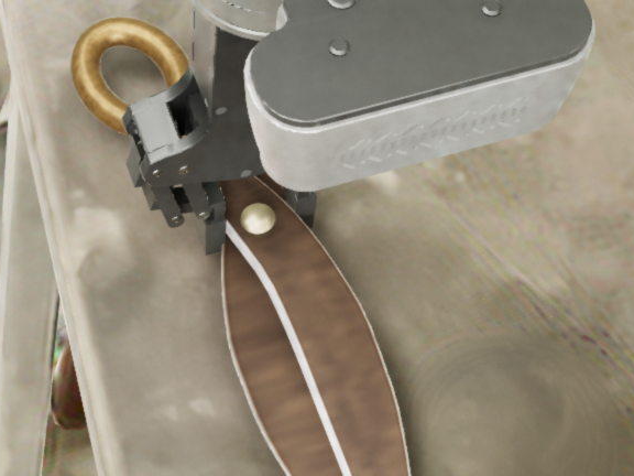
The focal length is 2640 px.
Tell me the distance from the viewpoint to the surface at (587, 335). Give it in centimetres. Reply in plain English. 94.5 cm from the camera.
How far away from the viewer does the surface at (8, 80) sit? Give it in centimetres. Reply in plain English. The surface at (8, 80) sits about 157.7 cm away.
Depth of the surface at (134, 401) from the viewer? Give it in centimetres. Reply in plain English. Around 91.9 cm.
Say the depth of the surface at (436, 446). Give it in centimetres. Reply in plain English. Looks like 91.8 cm.
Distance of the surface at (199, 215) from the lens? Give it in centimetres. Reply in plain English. Looks like 91.4 cm.
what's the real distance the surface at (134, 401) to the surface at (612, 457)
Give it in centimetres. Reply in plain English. About 16.7 cm, straight-line.
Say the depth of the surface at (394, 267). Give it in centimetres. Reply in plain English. Roughly 95.5 cm from the viewpoint.
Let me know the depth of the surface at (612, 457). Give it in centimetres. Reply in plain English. Close to 92.0 cm.
